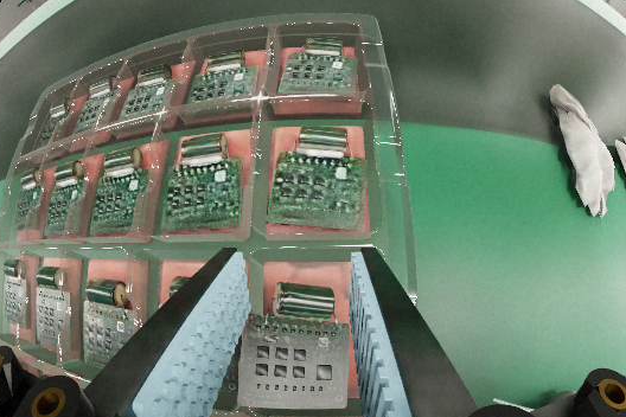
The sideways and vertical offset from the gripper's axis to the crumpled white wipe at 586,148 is 8.7 in to the right and 2.5 in up.
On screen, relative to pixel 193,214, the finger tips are lower.
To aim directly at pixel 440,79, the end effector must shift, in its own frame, up.
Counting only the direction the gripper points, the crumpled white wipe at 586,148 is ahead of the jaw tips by 3.4 in.
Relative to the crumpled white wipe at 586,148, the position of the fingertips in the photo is lower.
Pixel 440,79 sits 7.3 in from the camera.
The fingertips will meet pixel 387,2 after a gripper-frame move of 3.0 in to the right, 8.2 in up and 8.4 in forward.
